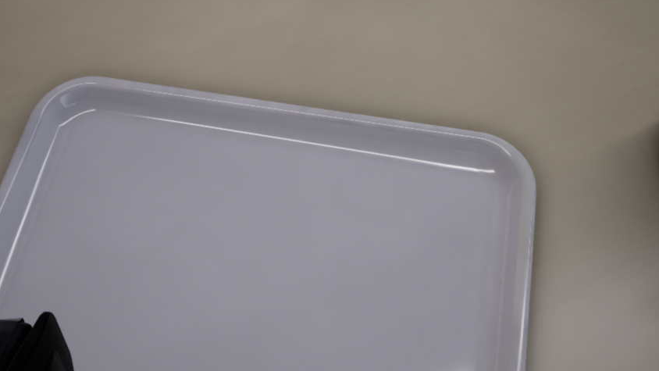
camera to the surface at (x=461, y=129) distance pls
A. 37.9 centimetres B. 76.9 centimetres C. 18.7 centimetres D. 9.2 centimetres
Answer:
A
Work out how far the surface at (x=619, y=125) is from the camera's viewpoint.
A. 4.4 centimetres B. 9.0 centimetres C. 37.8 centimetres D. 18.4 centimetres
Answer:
C
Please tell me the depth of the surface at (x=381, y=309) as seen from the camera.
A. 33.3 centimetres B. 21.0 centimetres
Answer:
A
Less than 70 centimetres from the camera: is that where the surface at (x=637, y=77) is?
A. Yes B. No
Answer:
A
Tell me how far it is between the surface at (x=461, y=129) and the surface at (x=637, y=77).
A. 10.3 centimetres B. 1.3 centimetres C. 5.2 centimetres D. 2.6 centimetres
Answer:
A
